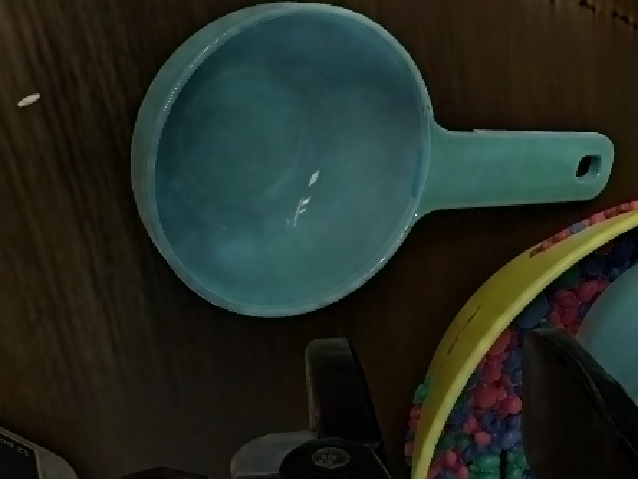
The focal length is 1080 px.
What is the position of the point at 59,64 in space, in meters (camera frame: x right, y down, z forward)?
(-0.070, -0.047, 0.283)

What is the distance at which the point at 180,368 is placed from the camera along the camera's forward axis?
1.047 ft

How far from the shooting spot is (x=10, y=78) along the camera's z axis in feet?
0.919

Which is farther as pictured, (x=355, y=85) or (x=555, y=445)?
(x=355, y=85)

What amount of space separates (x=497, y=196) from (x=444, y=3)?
0.187 ft

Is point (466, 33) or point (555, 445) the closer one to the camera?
point (555, 445)

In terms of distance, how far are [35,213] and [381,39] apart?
0.106 metres

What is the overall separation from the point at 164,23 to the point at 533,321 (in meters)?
0.131

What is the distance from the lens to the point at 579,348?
0.526 feet

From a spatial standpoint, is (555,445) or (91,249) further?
(91,249)

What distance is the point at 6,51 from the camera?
0.912ft

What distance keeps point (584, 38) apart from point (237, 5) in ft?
0.347

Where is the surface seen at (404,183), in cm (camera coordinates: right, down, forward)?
(2.3, -1.5, 29.7)

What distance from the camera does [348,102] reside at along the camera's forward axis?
0.990 feet

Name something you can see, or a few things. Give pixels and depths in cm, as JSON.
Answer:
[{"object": "teal scoop", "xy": [305, 134], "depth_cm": 30.6}]

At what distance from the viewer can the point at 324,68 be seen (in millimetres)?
296

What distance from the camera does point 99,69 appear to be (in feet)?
0.940

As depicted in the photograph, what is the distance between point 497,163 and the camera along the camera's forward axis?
30.5 cm
